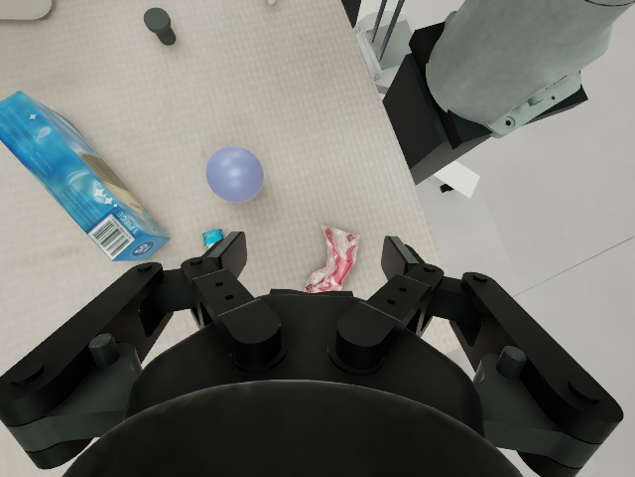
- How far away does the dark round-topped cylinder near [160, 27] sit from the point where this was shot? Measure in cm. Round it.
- Around 29 cm.
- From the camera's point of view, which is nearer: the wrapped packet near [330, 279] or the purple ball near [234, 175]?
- Going with the purple ball.
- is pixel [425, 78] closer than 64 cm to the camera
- Yes.
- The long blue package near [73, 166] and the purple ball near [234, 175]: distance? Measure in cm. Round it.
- Looks like 16 cm.
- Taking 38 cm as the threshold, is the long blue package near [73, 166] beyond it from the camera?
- No.
